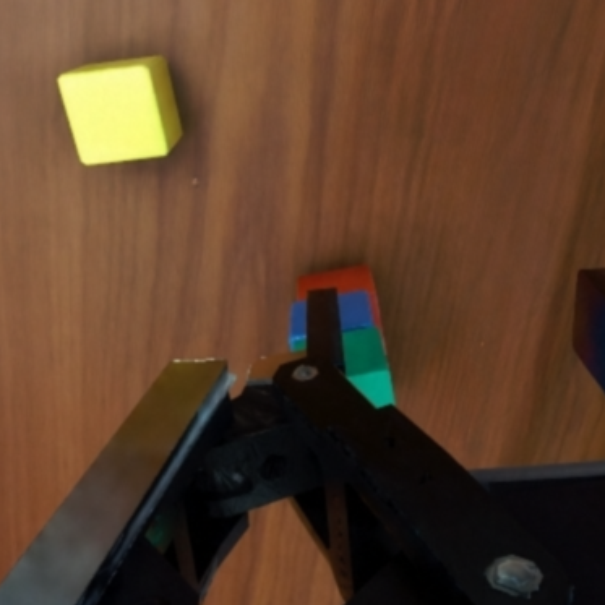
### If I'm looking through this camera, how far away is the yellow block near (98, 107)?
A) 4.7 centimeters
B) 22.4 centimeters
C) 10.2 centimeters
B) 22.4 centimeters

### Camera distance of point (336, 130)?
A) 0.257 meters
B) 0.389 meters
A) 0.257 meters

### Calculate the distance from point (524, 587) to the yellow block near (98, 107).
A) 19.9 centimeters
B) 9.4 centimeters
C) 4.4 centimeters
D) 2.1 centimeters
A) 19.9 centimeters

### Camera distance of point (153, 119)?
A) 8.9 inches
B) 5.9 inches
A) 8.9 inches

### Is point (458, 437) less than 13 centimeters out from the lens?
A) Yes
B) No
B) No

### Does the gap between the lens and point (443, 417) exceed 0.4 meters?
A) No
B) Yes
A) No

